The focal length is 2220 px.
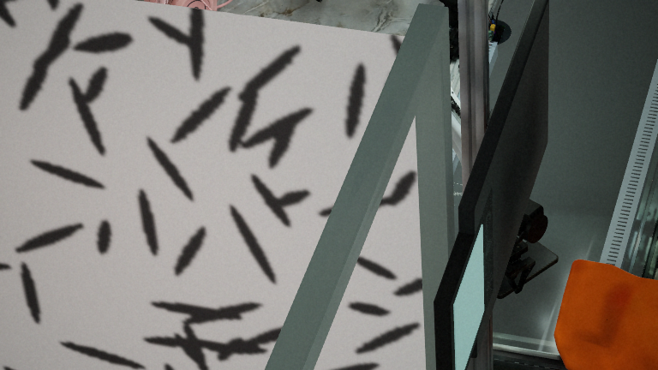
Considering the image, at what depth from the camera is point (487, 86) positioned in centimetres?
362.2

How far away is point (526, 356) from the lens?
4070mm

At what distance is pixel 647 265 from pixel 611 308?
0.16 meters

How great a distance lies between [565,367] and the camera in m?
4.01

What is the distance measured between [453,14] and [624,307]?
889mm

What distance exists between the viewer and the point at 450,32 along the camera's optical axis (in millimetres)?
4758

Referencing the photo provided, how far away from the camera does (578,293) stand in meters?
4.16

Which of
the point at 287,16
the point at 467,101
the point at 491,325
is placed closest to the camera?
the point at 467,101

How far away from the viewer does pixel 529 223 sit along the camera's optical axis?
3996 mm

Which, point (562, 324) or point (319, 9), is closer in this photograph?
point (562, 324)

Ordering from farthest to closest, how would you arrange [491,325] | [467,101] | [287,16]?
[287,16] → [491,325] → [467,101]

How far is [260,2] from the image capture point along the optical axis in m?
4.90

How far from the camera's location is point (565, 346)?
4.05 meters

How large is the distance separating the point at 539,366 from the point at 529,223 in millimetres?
280

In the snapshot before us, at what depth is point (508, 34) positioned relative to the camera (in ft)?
15.86

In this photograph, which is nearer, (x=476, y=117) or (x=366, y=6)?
(x=476, y=117)

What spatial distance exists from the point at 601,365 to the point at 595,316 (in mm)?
129

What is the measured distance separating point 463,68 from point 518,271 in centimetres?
64.4

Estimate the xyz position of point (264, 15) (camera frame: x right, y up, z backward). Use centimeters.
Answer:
(-14.2, 37.1, -486.1)

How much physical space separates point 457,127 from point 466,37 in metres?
0.48

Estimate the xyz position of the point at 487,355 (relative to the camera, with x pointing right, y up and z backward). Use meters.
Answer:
(0.287, -0.309, -4.013)

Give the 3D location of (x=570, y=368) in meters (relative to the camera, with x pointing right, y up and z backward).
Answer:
(0.435, -0.332, -4.005)

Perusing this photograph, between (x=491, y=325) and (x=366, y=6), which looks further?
(x=366, y=6)
